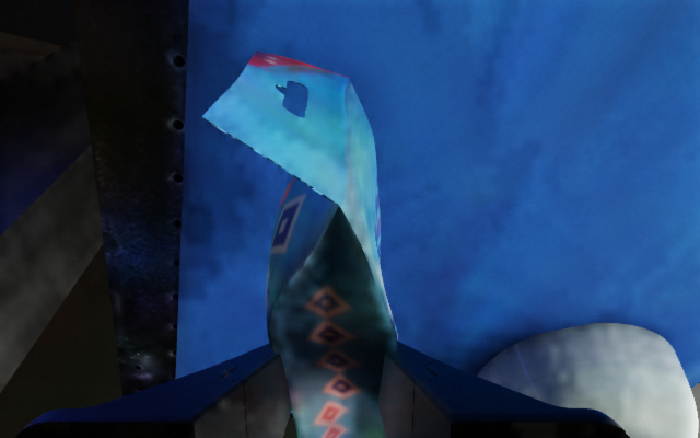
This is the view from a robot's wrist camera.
From the blue packet near (326, 331) to the spot at pixel (629, 261) it is 215 millimetres.
The distance between the lens and the blue packet near (326, 331) is 112 millimetres.
The camera is separated from the spot at pixel (260, 298) by 267 millimetres.
A string stretched from the spot at pixel (143, 199) to the spot at pixel (264, 320) would measure 108 millimetres.
